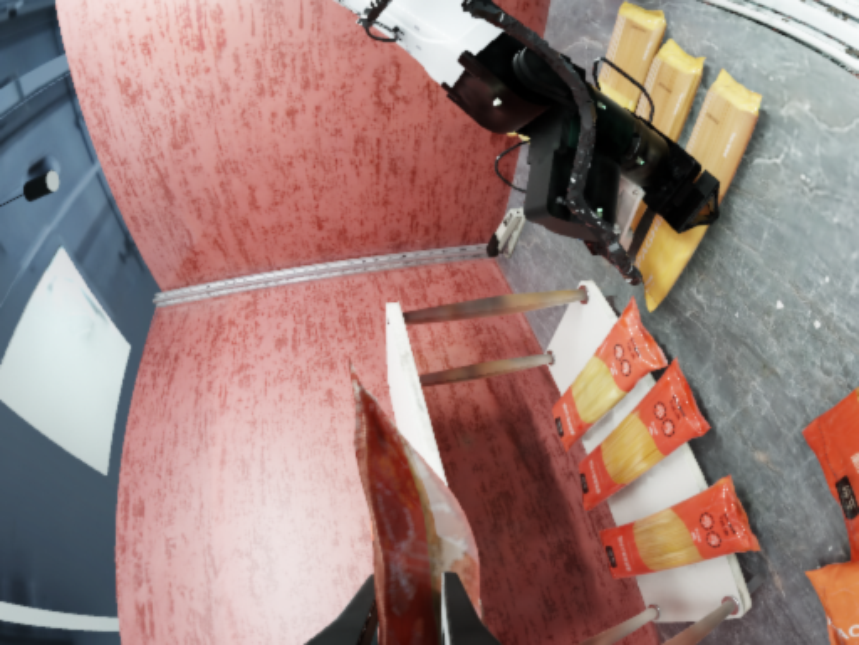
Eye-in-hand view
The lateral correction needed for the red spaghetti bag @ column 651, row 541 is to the right.
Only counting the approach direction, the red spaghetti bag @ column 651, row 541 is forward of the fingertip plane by 22 cm.
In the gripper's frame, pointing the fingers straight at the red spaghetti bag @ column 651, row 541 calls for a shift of 28 cm to the right and 22 cm down.
